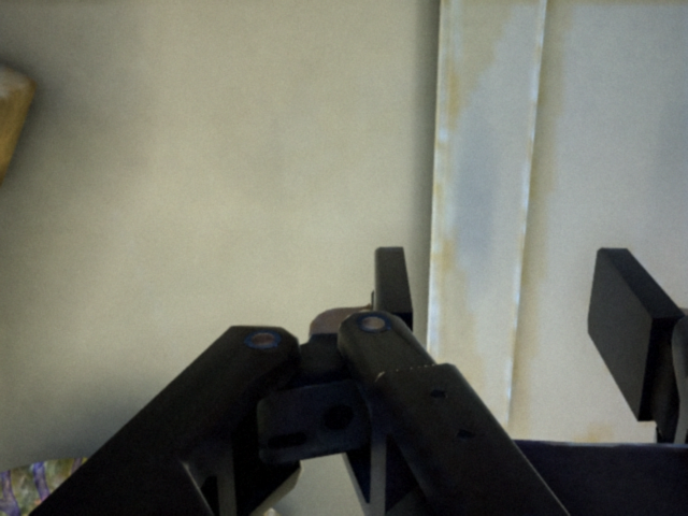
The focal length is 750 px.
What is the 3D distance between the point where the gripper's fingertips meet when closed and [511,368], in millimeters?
58

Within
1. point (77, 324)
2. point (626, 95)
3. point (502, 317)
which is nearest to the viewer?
point (626, 95)

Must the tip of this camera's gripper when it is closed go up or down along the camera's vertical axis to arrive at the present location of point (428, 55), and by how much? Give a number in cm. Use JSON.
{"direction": "up", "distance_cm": 5.9}

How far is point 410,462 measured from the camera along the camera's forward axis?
0.305 feet

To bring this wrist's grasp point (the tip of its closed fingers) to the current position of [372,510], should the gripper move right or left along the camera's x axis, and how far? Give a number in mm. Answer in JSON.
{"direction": "left", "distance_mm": 31}

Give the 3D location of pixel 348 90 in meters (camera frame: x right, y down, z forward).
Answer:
(0.001, -0.045, 0.204)

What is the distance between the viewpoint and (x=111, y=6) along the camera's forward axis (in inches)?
7.82

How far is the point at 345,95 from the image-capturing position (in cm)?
20.5

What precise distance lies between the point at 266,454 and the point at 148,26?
12.7cm

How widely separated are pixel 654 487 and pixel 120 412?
19.5 cm

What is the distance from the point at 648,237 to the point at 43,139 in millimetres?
173

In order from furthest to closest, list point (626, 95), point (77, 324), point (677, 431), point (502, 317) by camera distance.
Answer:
point (77, 324), point (502, 317), point (626, 95), point (677, 431)

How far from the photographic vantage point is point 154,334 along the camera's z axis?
23.8 cm

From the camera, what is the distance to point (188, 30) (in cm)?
20.0

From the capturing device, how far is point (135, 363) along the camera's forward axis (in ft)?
0.795

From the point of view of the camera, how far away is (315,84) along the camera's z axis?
204mm

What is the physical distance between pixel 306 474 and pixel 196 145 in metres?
0.118

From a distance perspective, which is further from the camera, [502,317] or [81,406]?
[81,406]

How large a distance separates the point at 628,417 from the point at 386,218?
0.324 ft

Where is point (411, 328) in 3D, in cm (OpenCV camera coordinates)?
(1.2, 1.3, 13.6)

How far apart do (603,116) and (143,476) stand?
15.5cm

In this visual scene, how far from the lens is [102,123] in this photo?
0.693 feet

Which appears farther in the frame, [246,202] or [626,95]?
[246,202]

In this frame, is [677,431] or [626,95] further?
[626,95]

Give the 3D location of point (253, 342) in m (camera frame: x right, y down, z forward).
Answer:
(-0.015, 0.014, 0.121)

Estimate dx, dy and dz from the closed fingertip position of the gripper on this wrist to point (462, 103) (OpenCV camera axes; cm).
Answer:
(-0.4, -4.5, 1.8)

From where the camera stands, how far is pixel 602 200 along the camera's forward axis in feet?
0.677
